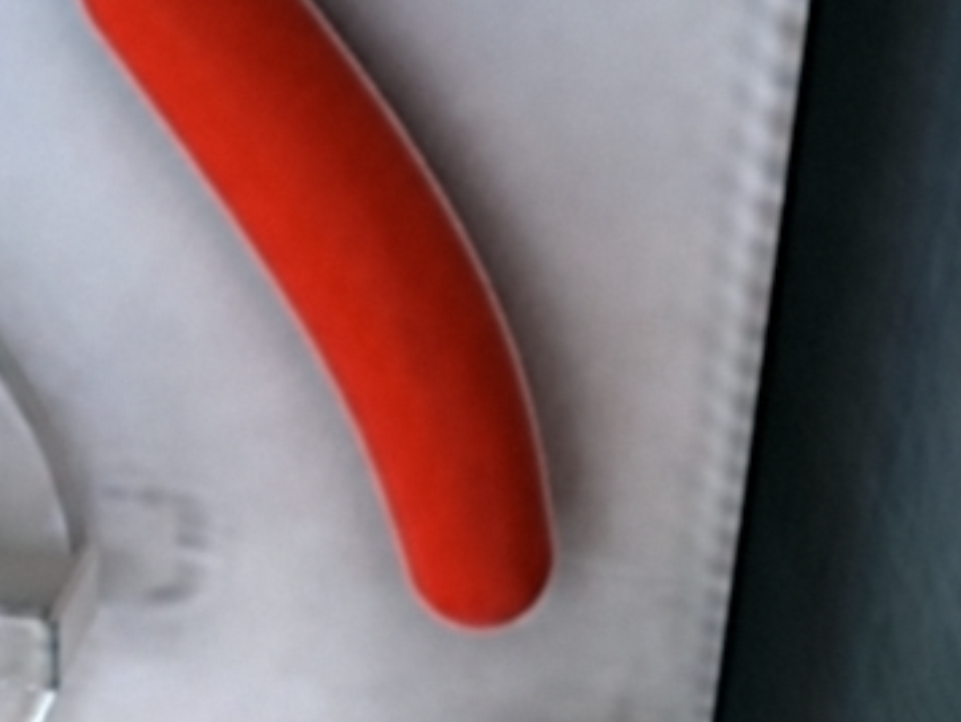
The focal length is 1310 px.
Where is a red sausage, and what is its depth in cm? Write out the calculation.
Location: (472, 564)
Edges: (272, 278), (436, 185)
Span in pixels = sqrt((436 - 272)^2 + (278 - 185)^2) = 189 px
Real span ≈ 2.4 cm
Distance from the camera = focal length * real span / span in pixels = 1310 * 2.4 / 189 = 16.6 cm
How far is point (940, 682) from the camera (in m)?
0.197
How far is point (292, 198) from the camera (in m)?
0.157
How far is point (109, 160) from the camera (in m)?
0.182
